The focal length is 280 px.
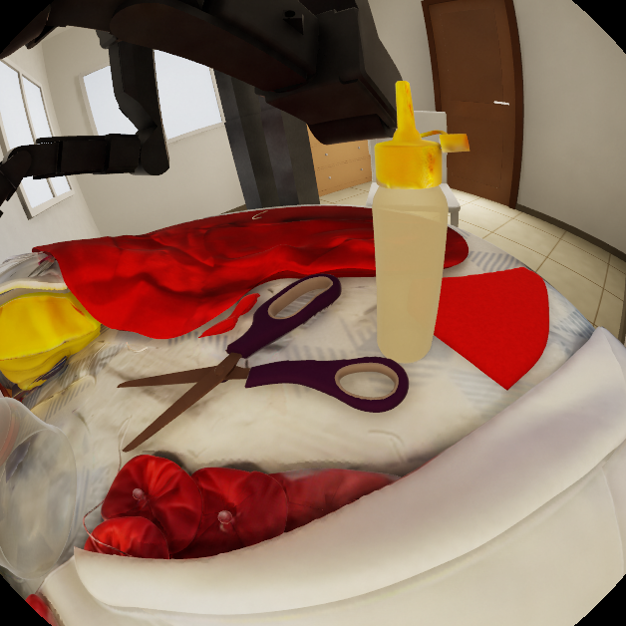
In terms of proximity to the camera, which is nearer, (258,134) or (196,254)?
(196,254)

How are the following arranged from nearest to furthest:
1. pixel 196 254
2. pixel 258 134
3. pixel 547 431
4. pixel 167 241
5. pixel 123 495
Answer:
1. pixel 547 431
2. pixel 123 495
3. pixel 196 254
4. pixel 167 241
5. pixel 258 134

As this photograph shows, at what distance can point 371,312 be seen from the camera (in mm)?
198

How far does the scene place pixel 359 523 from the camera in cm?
7.6

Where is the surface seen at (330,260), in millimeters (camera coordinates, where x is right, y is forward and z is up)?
(15, 232, 44)

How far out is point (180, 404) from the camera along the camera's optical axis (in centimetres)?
15.1

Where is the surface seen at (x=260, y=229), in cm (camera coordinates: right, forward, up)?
(-6.4, 32.8, 10.1)

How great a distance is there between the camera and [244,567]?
6.6cm

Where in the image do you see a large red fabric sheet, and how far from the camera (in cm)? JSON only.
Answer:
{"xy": [160, 296], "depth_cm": 23.0}

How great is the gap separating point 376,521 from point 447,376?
97mm

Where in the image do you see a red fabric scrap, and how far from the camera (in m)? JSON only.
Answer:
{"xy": [242, 304], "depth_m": 0.214}

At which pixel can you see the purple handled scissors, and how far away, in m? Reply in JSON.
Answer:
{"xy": [327, 377], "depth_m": 0.151}

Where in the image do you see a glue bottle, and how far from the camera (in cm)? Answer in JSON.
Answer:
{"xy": [407, 272], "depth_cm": 11.7}

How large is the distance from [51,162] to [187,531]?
1.891ft

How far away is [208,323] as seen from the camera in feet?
0.72

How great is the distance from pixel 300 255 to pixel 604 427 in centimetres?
24.9

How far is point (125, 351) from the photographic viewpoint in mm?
210

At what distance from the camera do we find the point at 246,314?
0.22 metres

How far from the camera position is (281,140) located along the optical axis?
0.42 metres

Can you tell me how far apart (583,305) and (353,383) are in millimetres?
1688

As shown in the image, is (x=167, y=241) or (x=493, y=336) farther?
(x=167, y=241)
